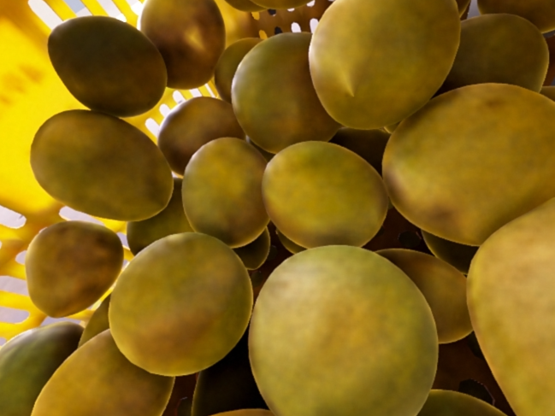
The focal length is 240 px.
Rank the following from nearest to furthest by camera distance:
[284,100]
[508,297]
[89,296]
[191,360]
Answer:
[508,297] → [191,360] → [284,100] → [89,296]

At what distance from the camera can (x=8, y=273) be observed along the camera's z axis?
13.3 cm

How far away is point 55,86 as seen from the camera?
0.427ft

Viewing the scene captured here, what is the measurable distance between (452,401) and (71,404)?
0.118 metres

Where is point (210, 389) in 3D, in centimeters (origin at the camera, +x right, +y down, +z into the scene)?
(-2.5, 6.7, 8.6)

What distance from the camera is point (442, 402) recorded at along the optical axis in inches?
2.86

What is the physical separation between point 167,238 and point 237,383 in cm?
5.8

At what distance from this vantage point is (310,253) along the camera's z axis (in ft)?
0.222

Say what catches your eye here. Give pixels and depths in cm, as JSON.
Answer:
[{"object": "lemon", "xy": [396, 73], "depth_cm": 5.9}]

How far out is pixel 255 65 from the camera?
100 mm

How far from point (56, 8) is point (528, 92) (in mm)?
209

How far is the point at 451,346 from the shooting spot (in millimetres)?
105

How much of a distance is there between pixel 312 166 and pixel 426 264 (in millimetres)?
59

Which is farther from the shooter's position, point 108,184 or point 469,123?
point 108,184

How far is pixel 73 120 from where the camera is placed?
0.109 m

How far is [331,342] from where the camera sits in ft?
0.154

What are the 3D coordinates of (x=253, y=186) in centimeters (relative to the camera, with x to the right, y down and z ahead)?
(-1.1, -0.9, 10.4)

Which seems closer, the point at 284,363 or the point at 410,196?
the point at 284,363
